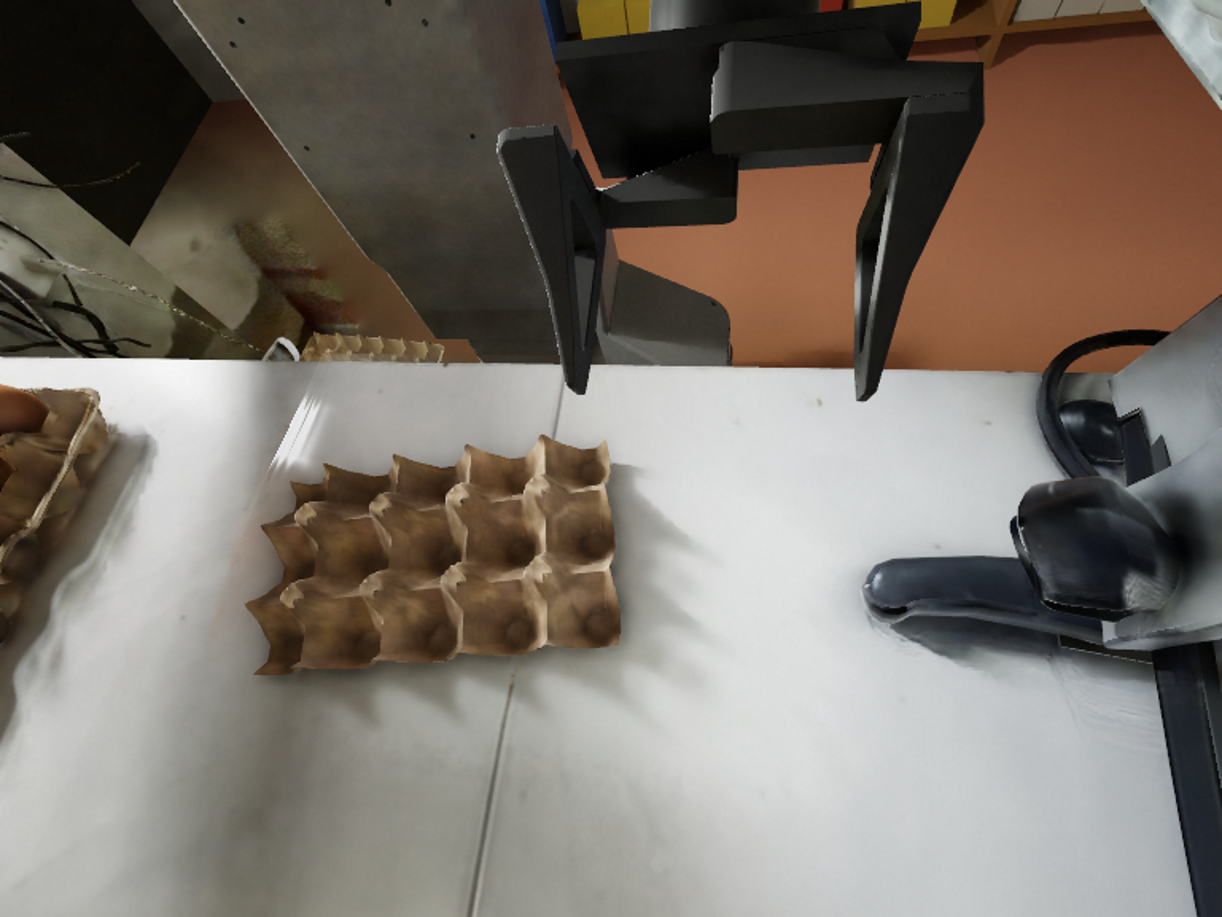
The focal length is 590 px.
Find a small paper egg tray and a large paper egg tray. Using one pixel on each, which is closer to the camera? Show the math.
Small paper egg tray: pixel (390, 538), depth ≈ 34.9 cm
Large paper egg tray: pixel (83, 422), depth ≈ 42.4 cm
Comparison: 34.9 < 42.4
Closer to the camera: small paper egg tray
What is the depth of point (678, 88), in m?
0.19
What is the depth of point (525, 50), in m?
0.45
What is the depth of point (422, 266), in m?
0.56
